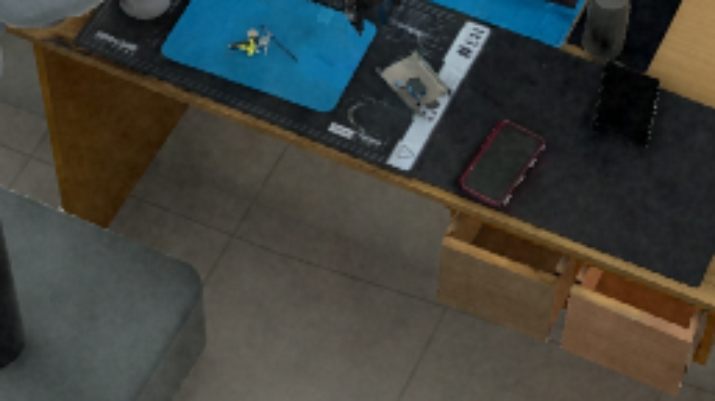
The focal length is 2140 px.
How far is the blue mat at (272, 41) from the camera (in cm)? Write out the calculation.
True size ≈ 30.0 cm
Opposite edges: (185, 11), (355, 70)
Apparent size = √((355 - 185)² + (70 - 11)²) = 180 px
Depth = focal length · true size / apparent size = 2140 · 30.0 / 180 = 356.7 cm
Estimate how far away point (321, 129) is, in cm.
339.1
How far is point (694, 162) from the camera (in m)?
3.414
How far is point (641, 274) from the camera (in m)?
3.288
